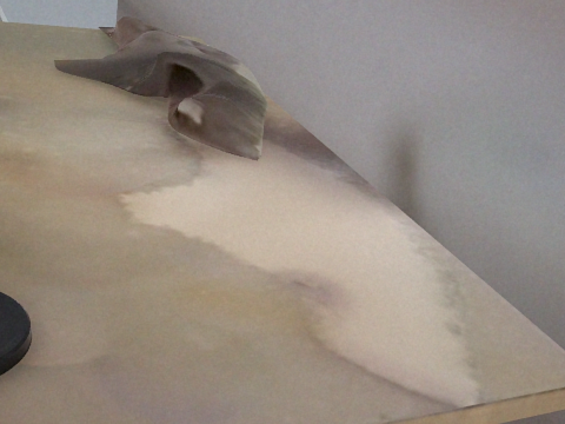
Q1. Measure point (x=214, y=114) to the grey cloth near (x=198, y=78), straight line. (in cm) No need to be exact. Return JSON.
A1. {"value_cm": 7}

Q2. What is the depth value of point (x=144, y=35) (cm)? No need to be exact. Return JSON.
A2. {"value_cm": 82}

Q3. How far from the camera would you say the grey cloth near (x=198, y=78) is (cm)? No need to be exact. Return JSON.
A3. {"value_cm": 69}

Q4. Can you tell how far point (x=106, y=77) is from the camera (cm)? No need to be exact. Return JSON.
A4. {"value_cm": 73}

Q5. How far is point (x=208, y=107) away from point (x=106, y=77) (cm)? No need to be exact. Return JSON.
A5. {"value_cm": 15}

